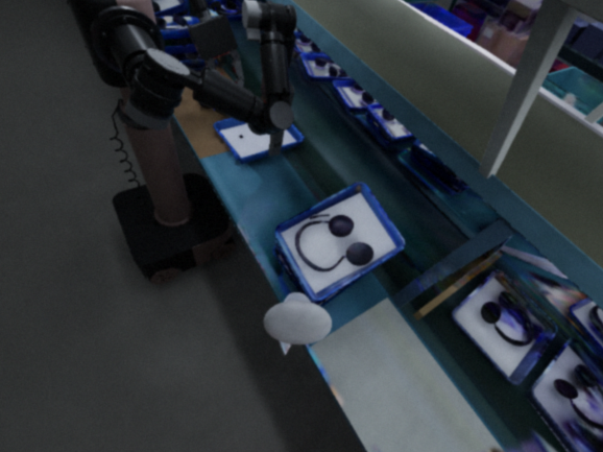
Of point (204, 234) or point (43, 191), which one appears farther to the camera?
point (43, 191)

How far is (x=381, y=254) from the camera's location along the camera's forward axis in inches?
33.88

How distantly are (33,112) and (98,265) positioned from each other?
4.630ft

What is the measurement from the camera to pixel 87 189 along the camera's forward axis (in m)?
1.959

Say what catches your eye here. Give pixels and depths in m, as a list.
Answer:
- blue tray (247,159): 1.198 m

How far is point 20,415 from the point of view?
132.0 cm

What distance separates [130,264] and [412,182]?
1516mm

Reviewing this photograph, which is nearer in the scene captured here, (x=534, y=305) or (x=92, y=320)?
(x=534, y=305)

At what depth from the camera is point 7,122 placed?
2174 millimetres

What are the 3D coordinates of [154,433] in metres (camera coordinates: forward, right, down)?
(1.334, -0.592, 0.852)

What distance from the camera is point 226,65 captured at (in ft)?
5.223

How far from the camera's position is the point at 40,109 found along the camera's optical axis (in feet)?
7.506

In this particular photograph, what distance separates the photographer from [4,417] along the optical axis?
131.3 centimetres

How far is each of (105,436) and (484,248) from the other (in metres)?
1.567

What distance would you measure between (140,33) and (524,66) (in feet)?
2.712

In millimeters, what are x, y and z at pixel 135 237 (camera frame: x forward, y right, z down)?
(1547, -795, 52)

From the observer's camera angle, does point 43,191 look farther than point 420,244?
Yes

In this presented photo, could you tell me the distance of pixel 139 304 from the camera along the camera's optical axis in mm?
1615
